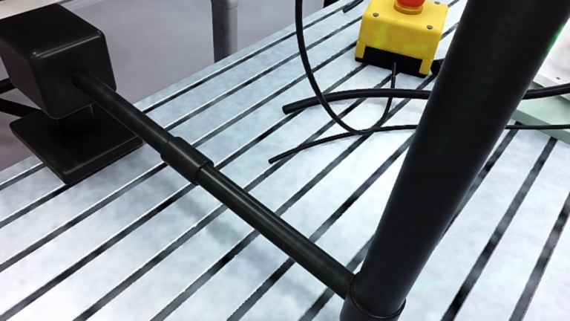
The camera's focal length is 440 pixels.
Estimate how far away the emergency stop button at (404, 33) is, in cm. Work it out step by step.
Physical span ≈ 7.5 cm
Edge pixels: (361, 22), (439, 42)
Apparent span = √((439 - 361)² + (42 - 22)²) = 81 px
Distance from the camera = focal length × physical span / apparent span = 440 × 7.5 / 81 = 40.7 cm
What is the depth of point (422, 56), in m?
0.42
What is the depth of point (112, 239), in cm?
28.2
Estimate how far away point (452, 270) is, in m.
0.28
